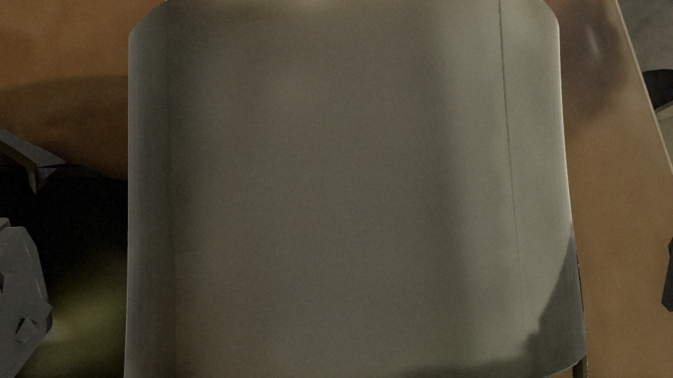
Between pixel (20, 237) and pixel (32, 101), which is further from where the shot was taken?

pixel (32, 101)

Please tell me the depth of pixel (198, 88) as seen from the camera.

about 6.2 centimetres

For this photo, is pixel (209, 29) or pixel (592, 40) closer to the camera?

pixel (209, 29)

